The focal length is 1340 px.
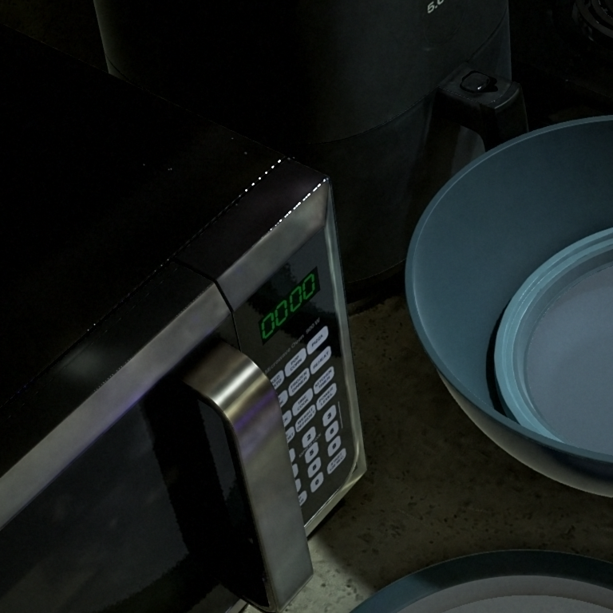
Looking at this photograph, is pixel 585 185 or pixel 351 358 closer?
pixel 351 358

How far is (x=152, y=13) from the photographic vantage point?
2.899 feet

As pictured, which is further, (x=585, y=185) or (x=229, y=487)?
(x=585, y=185)

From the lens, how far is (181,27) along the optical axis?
0.87 m

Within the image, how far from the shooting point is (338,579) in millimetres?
842

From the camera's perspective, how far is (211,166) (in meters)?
0.70

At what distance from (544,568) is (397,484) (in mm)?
121

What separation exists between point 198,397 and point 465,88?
0.38 m

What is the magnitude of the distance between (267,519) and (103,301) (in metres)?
0.14

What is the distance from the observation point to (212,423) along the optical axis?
0.68 m

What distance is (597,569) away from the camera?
0.81 m

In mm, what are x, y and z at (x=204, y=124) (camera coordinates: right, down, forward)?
(-55, -98, 720)

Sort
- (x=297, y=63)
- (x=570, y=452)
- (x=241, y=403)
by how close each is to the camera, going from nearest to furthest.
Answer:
1. (x=241, y=403)
2. (x=570, y=452)
3. (x=297, y=63)

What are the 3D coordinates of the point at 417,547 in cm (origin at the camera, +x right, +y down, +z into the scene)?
(7.0, 15.3, 85.2)

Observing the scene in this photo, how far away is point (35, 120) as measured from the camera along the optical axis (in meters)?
0.74

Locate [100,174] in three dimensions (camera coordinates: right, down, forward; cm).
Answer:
(-10.8, -6.9, 70.2)

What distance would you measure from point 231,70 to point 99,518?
13.76 inches

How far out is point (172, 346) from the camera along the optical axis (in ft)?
2.06

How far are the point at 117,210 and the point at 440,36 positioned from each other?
316 mm

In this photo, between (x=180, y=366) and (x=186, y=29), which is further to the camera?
(x=186, y=29)

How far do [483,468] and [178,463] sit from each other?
28.6 cm

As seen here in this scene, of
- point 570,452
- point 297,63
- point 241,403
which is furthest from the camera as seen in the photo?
point 297,63

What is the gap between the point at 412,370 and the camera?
3.119 feet
